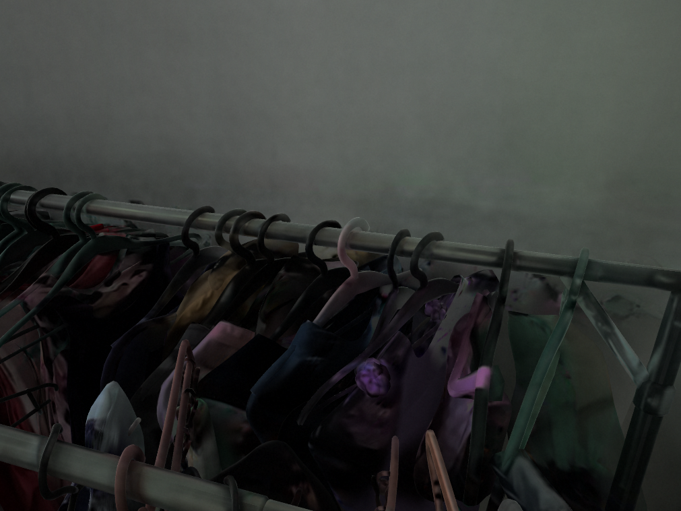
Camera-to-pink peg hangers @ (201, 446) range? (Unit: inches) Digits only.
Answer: 21.8
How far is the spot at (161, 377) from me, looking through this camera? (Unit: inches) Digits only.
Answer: 23.6
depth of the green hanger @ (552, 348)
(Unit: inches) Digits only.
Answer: 22.0
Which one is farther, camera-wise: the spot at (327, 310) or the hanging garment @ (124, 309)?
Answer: hanging garment @ (124, 309)
